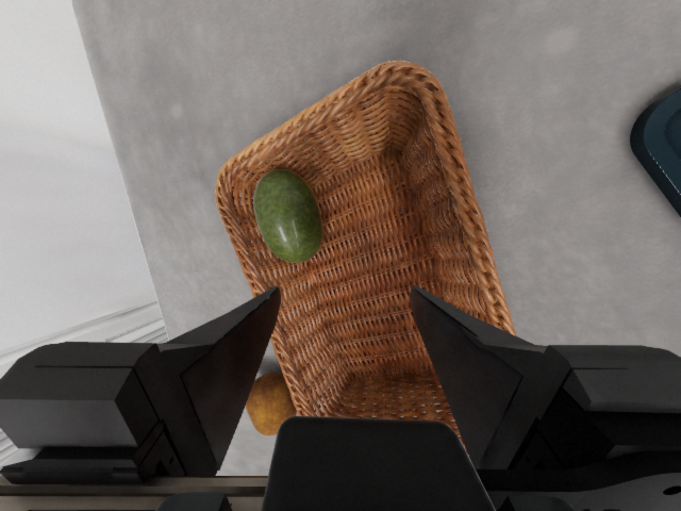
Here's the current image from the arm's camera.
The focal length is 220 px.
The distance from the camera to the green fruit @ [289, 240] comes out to 183 mm.
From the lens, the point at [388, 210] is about 211 mm away.
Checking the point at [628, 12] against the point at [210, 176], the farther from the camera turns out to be the point at [210, 176].
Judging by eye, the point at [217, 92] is 248 mm from the camera.
